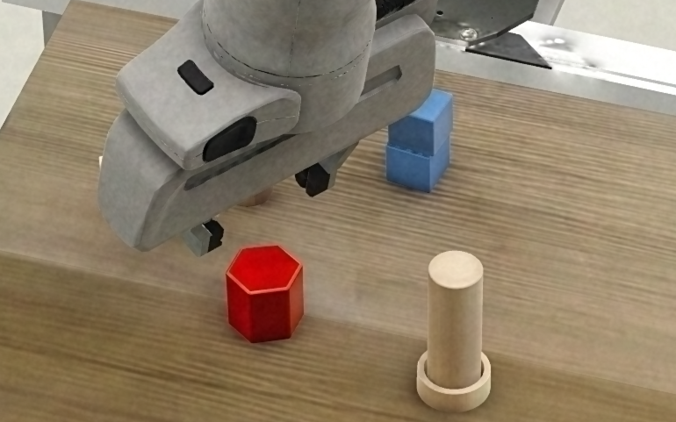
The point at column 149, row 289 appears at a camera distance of 2.03 m.
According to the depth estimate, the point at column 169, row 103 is 1.81 m from the camera.
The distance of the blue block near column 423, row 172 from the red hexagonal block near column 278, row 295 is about 0.15 m.
